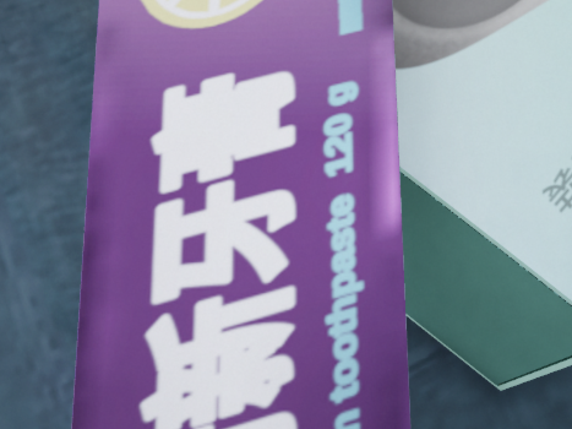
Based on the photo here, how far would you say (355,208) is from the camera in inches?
5.63

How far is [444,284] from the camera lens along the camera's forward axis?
0.816 ft

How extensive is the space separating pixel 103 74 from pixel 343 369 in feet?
0.231

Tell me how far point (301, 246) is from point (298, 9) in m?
0.048

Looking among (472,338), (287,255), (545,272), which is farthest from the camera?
(472,338)

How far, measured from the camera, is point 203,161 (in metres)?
0.144

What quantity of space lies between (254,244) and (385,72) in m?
0.041

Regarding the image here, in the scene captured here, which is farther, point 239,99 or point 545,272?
point 545,272

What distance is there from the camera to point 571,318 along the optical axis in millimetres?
208

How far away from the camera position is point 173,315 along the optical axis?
0.439ft

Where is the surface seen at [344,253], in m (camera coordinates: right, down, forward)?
(0.010, 0.007, 0.140)

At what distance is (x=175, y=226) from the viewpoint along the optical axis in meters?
0.140

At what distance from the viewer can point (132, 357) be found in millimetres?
131

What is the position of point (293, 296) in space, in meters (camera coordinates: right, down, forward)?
(0.001, 0.014, 0.137)

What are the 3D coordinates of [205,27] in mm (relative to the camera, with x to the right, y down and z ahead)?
(-16, -35, 154)

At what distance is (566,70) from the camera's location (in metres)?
0.222

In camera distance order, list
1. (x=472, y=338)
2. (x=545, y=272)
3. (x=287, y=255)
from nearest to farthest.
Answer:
1. (x=287, y=255)
2. (x=545, y=272)
3. (x=472, y=338)

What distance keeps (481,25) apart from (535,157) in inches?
1.57

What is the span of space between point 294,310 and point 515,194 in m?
0.095

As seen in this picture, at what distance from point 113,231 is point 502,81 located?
124 millimetres

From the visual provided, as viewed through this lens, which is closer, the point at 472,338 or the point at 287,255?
the point at 287,255

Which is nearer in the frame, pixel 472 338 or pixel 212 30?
pixel 212 30

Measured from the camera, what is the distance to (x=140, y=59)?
151mm
